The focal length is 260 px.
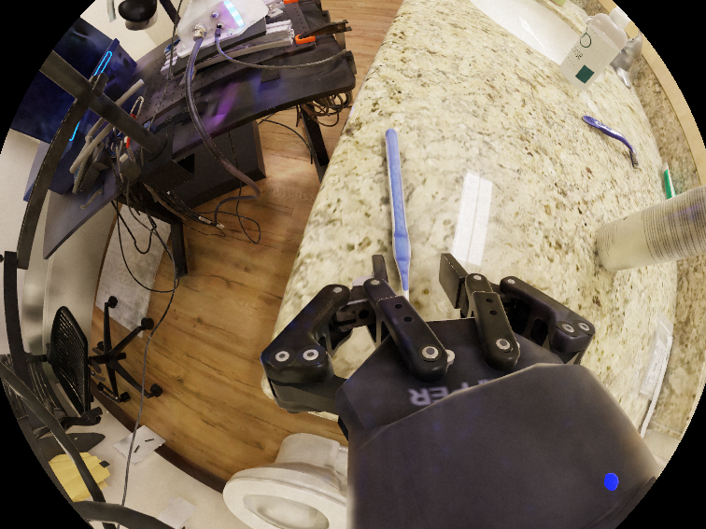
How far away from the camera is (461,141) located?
201mm

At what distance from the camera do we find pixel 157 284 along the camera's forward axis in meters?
1.07

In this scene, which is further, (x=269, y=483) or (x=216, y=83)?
(x=269, y=483)

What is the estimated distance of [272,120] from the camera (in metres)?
1.16

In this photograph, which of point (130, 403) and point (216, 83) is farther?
point (130, 403)

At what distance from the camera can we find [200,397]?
0.98m

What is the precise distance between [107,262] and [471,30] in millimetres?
1984

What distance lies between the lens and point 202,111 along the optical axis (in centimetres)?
35.8

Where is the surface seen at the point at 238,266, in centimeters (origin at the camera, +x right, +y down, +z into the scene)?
(-50.9, 0.8, 106.0)

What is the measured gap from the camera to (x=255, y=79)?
36.3cm

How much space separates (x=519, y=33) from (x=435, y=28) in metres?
0.49

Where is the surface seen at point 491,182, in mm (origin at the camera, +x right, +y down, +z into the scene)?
(122, -73, 195)

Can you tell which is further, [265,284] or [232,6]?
[265,284]

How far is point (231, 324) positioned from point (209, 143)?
875mm

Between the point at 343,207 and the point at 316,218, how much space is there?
0.02 m

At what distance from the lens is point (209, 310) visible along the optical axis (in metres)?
1.04

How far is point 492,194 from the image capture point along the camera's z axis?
0.633 feet
